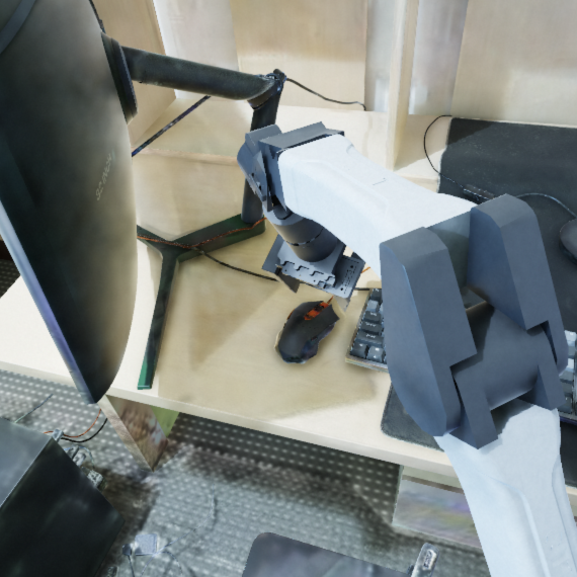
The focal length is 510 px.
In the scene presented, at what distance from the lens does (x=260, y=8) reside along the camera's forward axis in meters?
1.111

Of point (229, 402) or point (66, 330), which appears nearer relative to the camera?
point (66, 330)

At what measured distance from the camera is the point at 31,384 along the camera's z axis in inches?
67.26

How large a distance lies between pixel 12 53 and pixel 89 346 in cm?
28.5

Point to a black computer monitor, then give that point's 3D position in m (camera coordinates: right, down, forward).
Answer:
(43, 203), at (-0.197, -0.068, 0.405)

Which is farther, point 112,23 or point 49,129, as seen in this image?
point 112,23

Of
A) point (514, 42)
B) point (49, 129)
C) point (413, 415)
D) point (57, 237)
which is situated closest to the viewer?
point (413, 415)

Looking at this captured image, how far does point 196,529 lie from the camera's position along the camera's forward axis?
134.4cm

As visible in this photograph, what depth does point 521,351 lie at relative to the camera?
299 mm

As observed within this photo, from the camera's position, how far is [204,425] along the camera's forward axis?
155.6 centimetres

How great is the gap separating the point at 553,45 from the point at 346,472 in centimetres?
113.5

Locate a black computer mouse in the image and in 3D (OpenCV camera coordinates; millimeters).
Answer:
(322, 320), at (50, 47, 758)

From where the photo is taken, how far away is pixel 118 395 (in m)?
0.755

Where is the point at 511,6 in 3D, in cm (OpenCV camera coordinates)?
(42.7, -54.0, 97.5)

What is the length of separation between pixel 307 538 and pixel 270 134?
1117mm

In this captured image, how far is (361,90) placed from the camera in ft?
3.862

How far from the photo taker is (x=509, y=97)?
3.592ft

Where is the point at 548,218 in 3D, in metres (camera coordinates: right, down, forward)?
(0.466, -0.126, 0.917)

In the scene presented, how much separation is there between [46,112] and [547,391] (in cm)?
40.8
